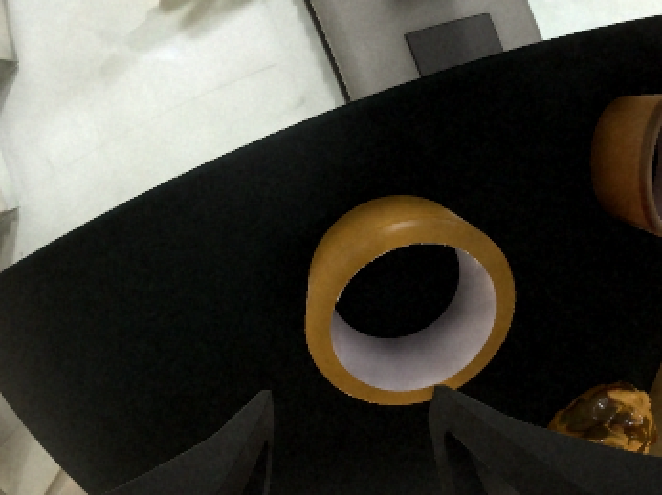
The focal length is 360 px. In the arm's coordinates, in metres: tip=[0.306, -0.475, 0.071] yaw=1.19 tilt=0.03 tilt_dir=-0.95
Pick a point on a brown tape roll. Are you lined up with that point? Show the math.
Brown tape roll: pixel (343, 255)
Where the gripper would land: (338, 277)
Offset right in the image ≈ -0.001 m
Offset up in the image ≈ 0.030 m
Image right, in the arm's axes = (cos(yaw), sin(yaw)) = (cos(1.19), sin(1.19)) = (0.372, 0.928)
Image up, in the arm's axes = (-sin(yaw), cos(yaw)) = (-0.928, 0.372)
Move = offset right · image right + offset up · image up = -0.001 · (0.372, 0.928) + 0.030 · (-0.928, 0.372) = (-0.028, 0.010) m
Goal = tip + move = (0.306, -0.475) + (-0.028, 0.010) = (0.278, -0.465) m
Distance to move = √((-0.028)² + 0.010²) = 0.030 m
Lined up (within 0.02 m)? 0.030 ≥ 0.02, so no
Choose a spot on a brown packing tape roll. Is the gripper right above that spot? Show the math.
Brown packing tape roll: pixel (632, 157)
Where the gripper would land: (338, 277)
Offset right in the image ≈ 0.153 m
Offset up in the image ≈ 0.074 m
Image right, in the arm's axes = (cos(yaw), sin(yaw)) = (cos(1.19), sin(1.19)) = (0.372, 0.928)
Image up, in the arm's axes = (-sin(yaw), cos(yaw)) = (-0.928, 0.372)
Move = offset right · image right + offset up · image up = 0.153 · (0.372, 0.928) + 0.074 · (-0.928, 0.372) = (-0.012, 0.170) m
Goal = tip + move = (0.306, -0.475) + (-0.012, 0.170) = (0.294, -0.305) m
Distance to move = √((-0.012)² + 0.170²) = 0.170 m
Lined up (within 0.02 m)? 0.170 ≥ 0.02, so no
